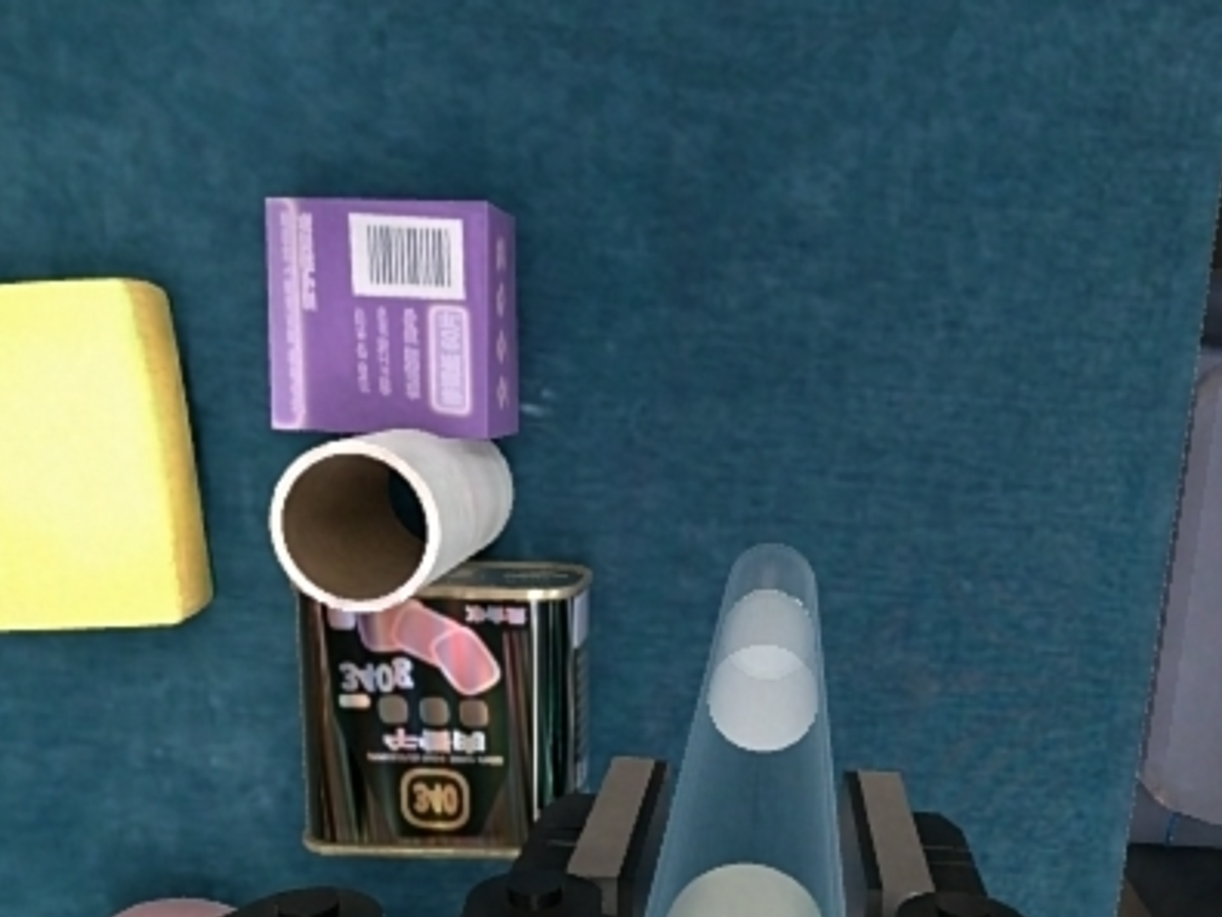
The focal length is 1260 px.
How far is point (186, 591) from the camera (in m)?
0.416
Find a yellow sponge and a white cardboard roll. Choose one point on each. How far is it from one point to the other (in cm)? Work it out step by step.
Yellow sponge: pixel (106, 455), depth ≈ 40.0 cm
White cardboard roll: pixel (467, 483), depth ≈ 38.2 cm
Difference in the image plane ≈ 12.0 cm
Depth difference = 40.0 − 38.2 = 1.8 cm
Straight-line distance = √(difference in the image plane² + depth difference²) = √(12.0² + 1.8²) = 12.1 cm
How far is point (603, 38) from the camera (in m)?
0.410
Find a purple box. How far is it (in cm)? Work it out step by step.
Pixel: (402, 288)
Opposite edges: (269, 319), (515, 319)
Apparent size = 515 − 269 = 246 px
Actual size ≈ 7.4 cm
Depth = focal length × actual size ÷ apparent size = 1260 × 7.4 ÷ 246 = 37.9 cm
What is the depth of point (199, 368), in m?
0.429
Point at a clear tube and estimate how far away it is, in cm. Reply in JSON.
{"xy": [773, 881], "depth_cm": 11.7}
